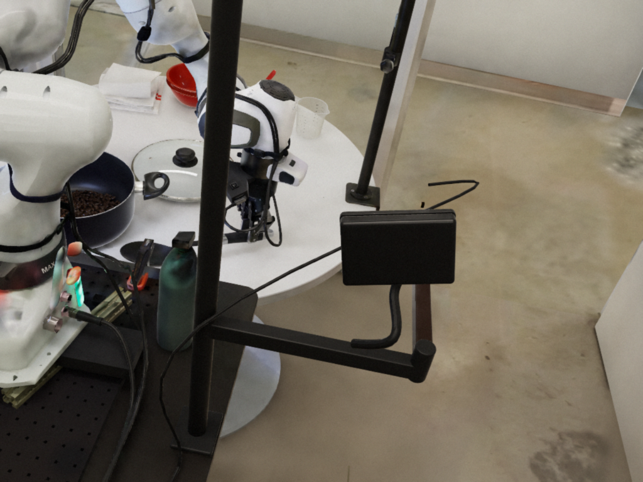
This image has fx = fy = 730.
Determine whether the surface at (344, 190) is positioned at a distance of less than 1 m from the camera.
No.

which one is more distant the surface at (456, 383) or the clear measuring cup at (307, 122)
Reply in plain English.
Looks like the surface at (456, 383).

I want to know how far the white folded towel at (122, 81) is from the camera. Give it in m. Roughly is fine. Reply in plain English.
It's roughly 1.9 m from the lens.

